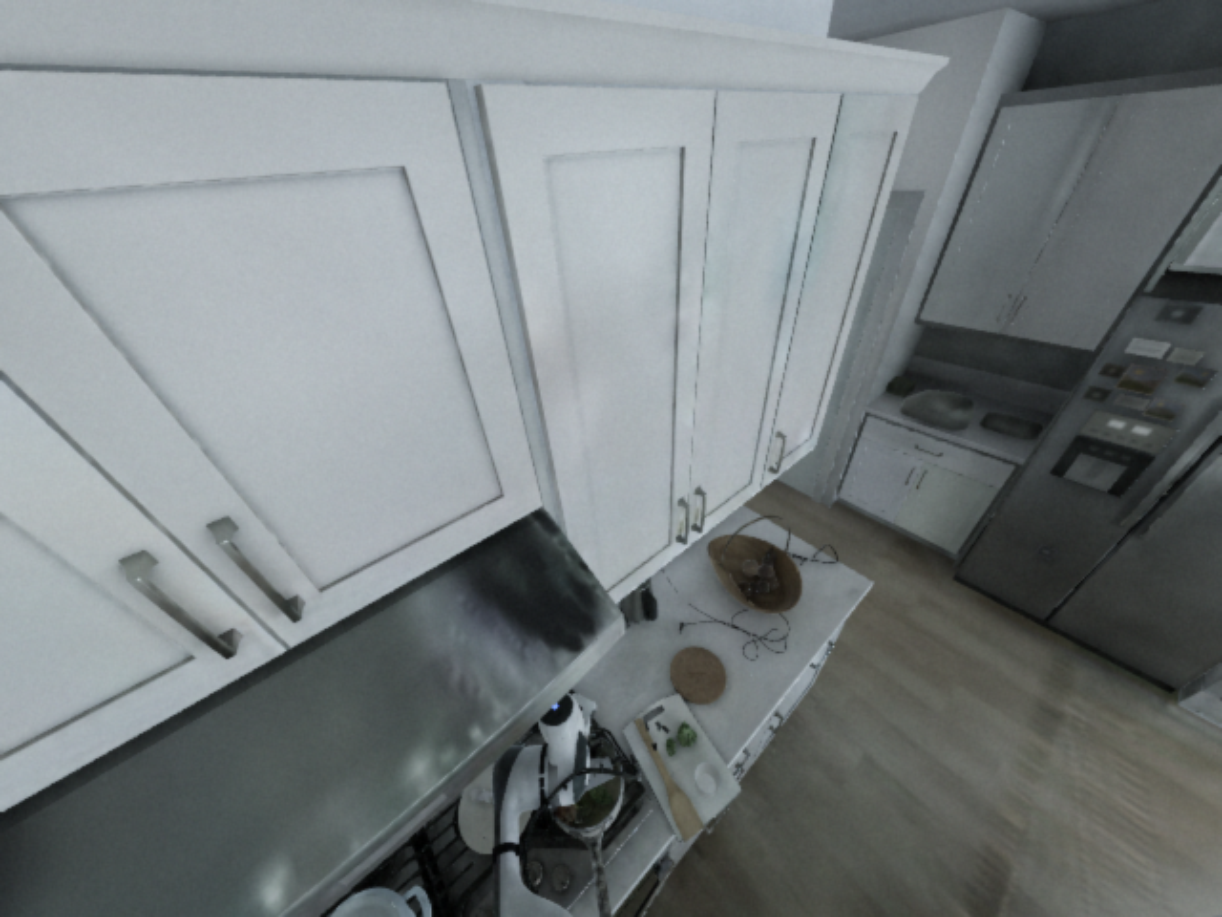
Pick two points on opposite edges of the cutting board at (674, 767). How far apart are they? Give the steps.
True span ≈ 21.2 cm
Opposite edges: (649, 784), (712, 743)
Apparent span = √((712 - 649)² + (784 - 743)²) = 75 px
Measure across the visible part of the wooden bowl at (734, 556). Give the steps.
True span ≈ 29.3 cm
Opposite edges: (723, 587), (790, 556)
Apparent span = √((790 - 723)² + (587 - 556)²) = 74 px
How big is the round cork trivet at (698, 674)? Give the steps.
True span ≈ 17.9 cm
Opposite edges: (679, 694), (716, 657)
Apparent span = √((716 - 679)² + (694 - 657)²) = 52 px
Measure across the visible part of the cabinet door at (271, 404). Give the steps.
True span ≈ 53.7 cm
Opposite edges: (271, 78), (271, 629)
Apparent span = 629 - 78 = 551 px
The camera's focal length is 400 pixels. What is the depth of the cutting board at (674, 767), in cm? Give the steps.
Distance from the camera = focal length · true span / apparent span = 400 · 21.2 / 75 = 113.1 cm
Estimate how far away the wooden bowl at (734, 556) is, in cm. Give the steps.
Distance from the camera = focal length · true span / apparent span = 400 · 29.3 / 74 = 158.4 cm
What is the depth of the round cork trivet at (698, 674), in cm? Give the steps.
Distance from the camera = focal length · true span / apparent span = 400 · 17.9 / 52 = 137.7 cm
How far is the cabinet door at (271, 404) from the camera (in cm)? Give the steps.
Distance from the camera = focal length · true span / apparent span = 400 · 53.7 / 551 = 39.0 cm
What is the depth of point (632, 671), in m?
1.376
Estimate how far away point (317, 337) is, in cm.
39.4
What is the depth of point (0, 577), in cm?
32.8
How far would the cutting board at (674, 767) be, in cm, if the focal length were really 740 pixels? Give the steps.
Distance from the camera = focal length · true span / apparent span = 740 · 21.2 / 75 = 209.2 cm
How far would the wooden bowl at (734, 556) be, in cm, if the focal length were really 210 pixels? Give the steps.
Distance from the camera = focal length · true span / apparent span = 210 · 29.3 / 74 = 83.1 cm
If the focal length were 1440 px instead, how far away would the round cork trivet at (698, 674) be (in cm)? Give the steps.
Distance from the camera = focal length · true span / apparent span = 1440 · 17.9 / 52 = 495.7 cm
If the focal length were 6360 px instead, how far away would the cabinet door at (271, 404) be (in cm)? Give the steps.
Distance from the camera = focal length · true span / apparent span = 6360 · 53.7 / 551 = 619.8 cm
